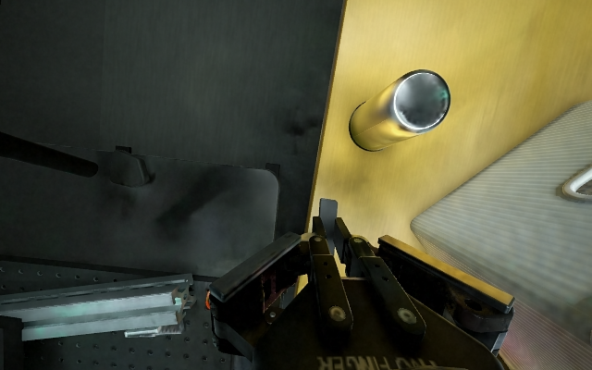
Find the depth of the steel cup at (396, 103).
[a] 14.6 centimeters [b] 8.4 centimeters
Answer: a
As seen in the photo, which lies farther from the camera: the surface at (70, 183) or the surface at (187, 99)?
[a] the surface at (187, 99) [b] the surface at (70, 183)
Answer: a
Which of the two, the surface at (576, 165) or the surface at (154, 23), is further from the camera?
[a] the surface at (154, 23) [b] the surface at (576, 165)
Answer: a
